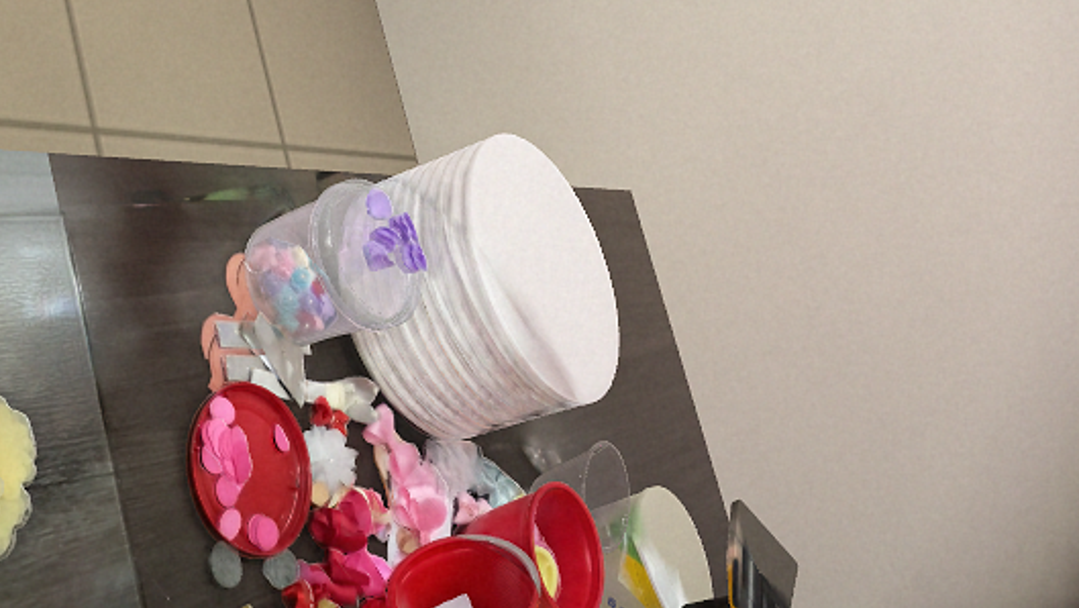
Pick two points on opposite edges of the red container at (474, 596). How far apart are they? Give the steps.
Physical span ≈ 9.7 cm
Opposite edges: (390, 579), (540, 579)
Span in pixels = 540 − 390 = 150 px
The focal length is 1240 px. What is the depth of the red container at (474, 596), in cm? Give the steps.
Distance from the camera = focal length × physical span / span in pixels = 1240 × 9.7 / 150 = 80.2 cm
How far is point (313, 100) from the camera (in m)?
2.332
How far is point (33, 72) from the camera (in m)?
1.762
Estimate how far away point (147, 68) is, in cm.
197.0
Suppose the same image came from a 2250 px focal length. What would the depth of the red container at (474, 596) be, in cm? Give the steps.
Distance from the camera = focal length × physical span / span in pixels = 2250 × 9.7 / 150 = 145.5 cm
